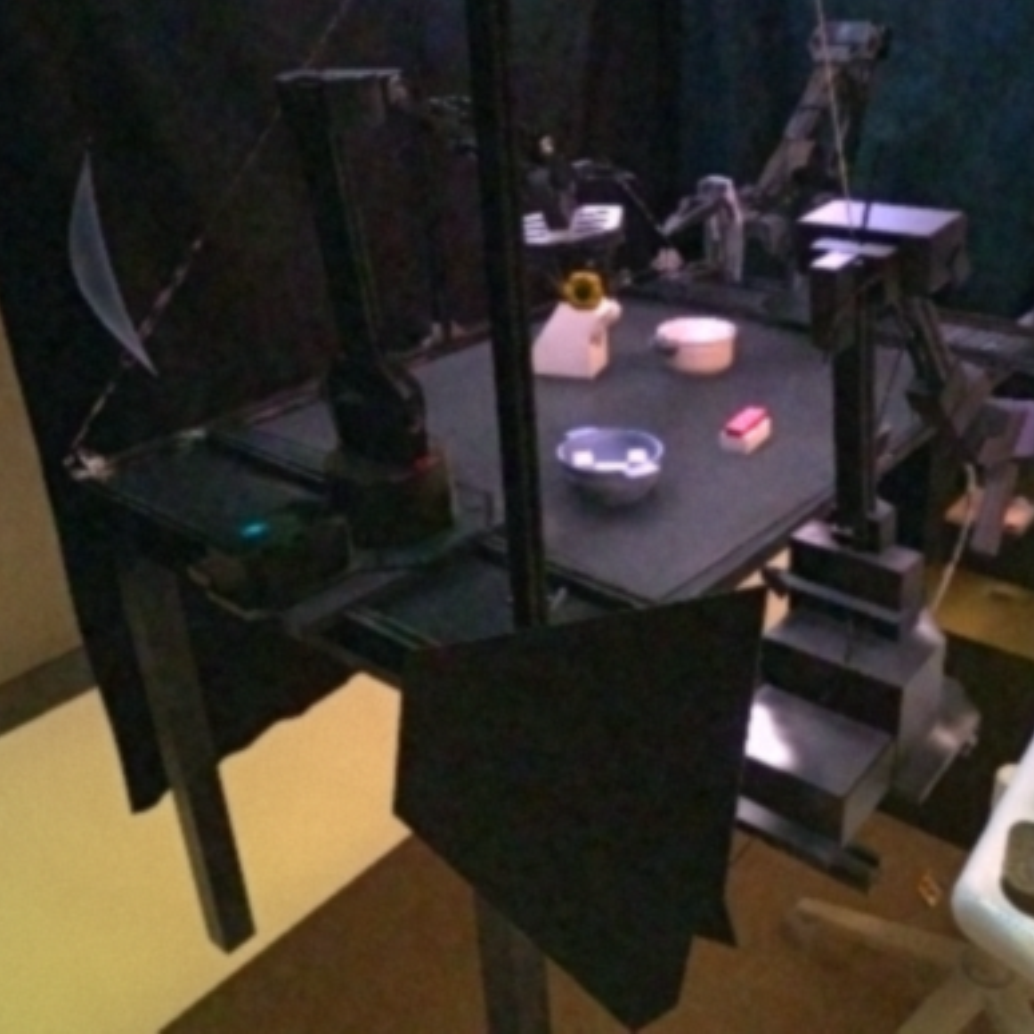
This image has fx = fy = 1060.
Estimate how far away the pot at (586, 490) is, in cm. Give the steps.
Actual span ≈ 11.1 cm
Edge pixels: (561, 466), (659, 466)
Span in the image = 659 − 561 = 98 px
Distance = focal length × actual span / span in the image = 1060 × 11.1 / 98 = 120.1 cm
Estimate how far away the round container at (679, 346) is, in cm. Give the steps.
Actual span ≈ 12.7 cm
Edge pixels: (649, 347), (734, 347)
Span in the image = 734 − 649 = 85 px
Distance = focal length × actual span / span in the image = 1060 × 12.7 / 85 = 158.4 cm
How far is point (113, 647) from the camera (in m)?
1.393
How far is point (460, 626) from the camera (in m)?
0.980
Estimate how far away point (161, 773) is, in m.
1.495
